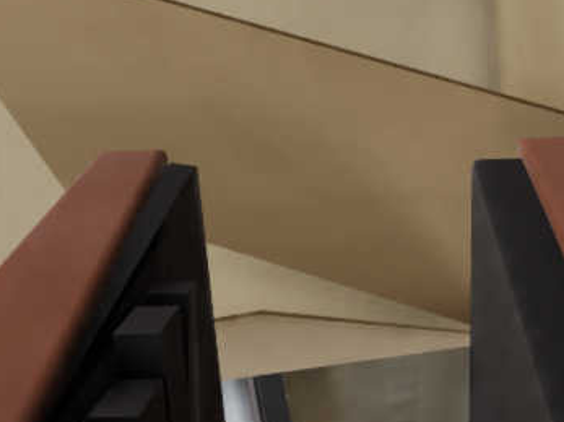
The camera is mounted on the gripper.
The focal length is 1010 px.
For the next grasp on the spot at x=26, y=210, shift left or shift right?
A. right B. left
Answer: B
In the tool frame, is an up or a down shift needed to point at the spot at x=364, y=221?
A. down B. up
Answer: A
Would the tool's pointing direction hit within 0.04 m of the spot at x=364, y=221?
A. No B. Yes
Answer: B
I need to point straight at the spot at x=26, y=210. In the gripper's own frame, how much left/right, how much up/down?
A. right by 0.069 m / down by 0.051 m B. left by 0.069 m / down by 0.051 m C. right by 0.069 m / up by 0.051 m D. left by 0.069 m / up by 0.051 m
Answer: B
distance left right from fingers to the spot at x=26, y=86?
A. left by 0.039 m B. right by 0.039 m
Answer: A
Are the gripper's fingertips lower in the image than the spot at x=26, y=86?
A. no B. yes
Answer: B
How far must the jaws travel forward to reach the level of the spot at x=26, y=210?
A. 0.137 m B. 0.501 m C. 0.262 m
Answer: A
